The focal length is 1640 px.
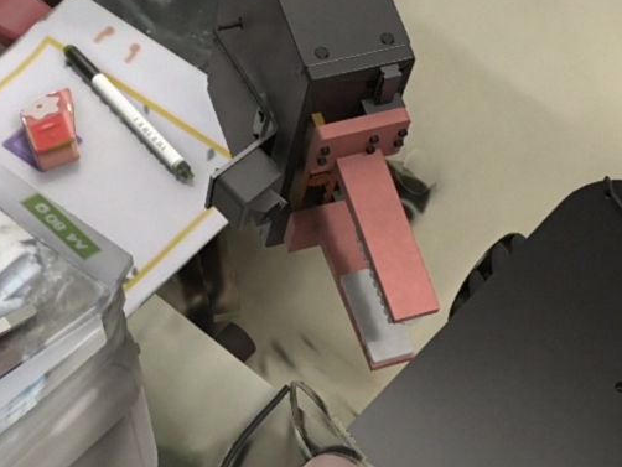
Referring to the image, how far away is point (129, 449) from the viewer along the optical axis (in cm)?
92.9

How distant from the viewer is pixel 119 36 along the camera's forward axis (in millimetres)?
1148

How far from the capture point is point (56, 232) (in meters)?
0.850

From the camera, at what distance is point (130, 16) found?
5.356ft

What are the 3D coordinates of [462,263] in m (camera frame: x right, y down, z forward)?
(0.195, 0.038, 2.101)

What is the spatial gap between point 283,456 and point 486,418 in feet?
1.575

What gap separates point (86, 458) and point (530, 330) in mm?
873

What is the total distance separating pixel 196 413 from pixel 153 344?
6.9 centimetres

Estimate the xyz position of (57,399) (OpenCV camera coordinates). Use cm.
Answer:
(-13.1, 8.6, 84.3)

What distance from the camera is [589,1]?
7.692 ft

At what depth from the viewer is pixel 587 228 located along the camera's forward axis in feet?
5.770

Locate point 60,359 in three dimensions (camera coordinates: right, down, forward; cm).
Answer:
(-12.3, 6.2, 80.1)

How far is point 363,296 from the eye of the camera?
2.208 ft

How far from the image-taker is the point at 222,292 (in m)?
1.995

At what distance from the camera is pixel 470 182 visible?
217.3 centimetres
